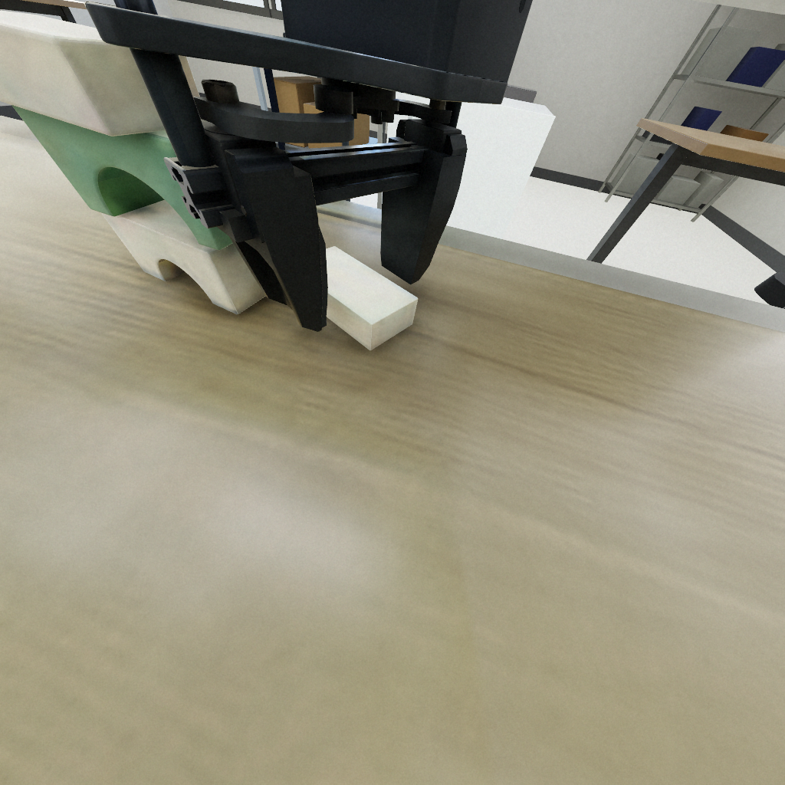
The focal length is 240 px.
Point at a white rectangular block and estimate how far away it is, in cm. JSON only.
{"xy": [350, 291], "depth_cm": 10.7}
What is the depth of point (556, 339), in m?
0.129
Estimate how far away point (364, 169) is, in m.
0.074
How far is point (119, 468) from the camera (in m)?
0.071
